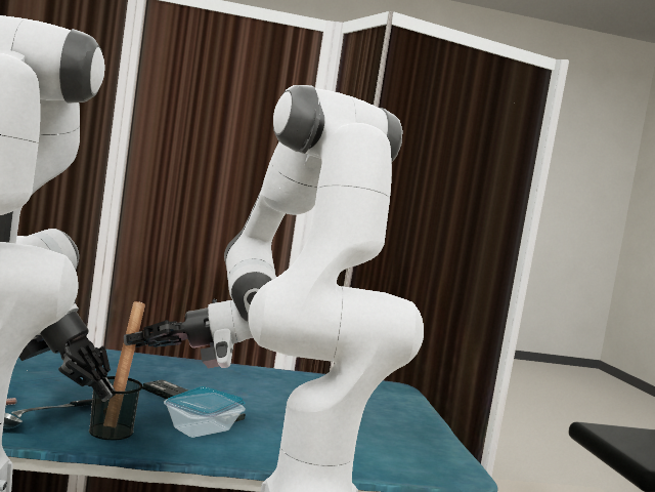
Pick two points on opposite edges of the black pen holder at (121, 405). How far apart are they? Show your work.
True size ≈ 8.2 cm
Edge pixels: (92, 404), (135, 412)
Size in pixels = sqrt((135 - 92)^2 + (412 - 404)^2) = 44 px
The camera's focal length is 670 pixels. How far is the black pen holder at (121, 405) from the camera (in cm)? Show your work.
Distance = focal length * true size / size in pixels = 670 * 8.2 / 44 = 124.9 cm
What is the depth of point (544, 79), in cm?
220.6
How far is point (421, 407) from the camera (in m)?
1.786
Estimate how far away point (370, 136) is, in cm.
97.0
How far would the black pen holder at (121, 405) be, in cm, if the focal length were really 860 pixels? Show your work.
Distance = focal length * true size / size in pixels = 860 * 8.2 / 44 = 160.3 cm
